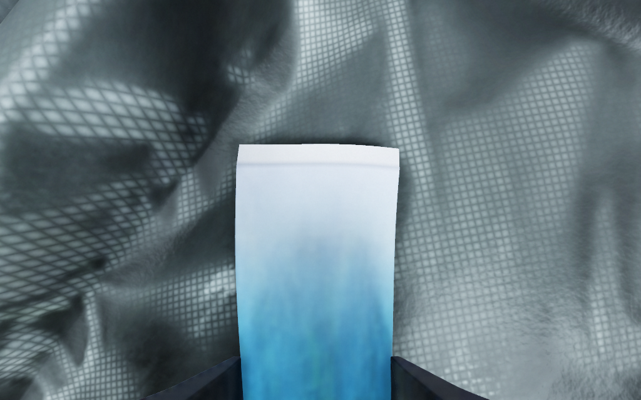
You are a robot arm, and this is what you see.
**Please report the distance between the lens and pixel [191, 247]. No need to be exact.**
13 cm

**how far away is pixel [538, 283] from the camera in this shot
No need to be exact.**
12 cm

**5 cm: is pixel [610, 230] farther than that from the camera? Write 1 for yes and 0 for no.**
1

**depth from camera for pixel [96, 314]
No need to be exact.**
13 cm

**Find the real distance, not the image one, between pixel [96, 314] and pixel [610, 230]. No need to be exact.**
19 cm

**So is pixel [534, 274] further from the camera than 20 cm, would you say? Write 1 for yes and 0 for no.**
0

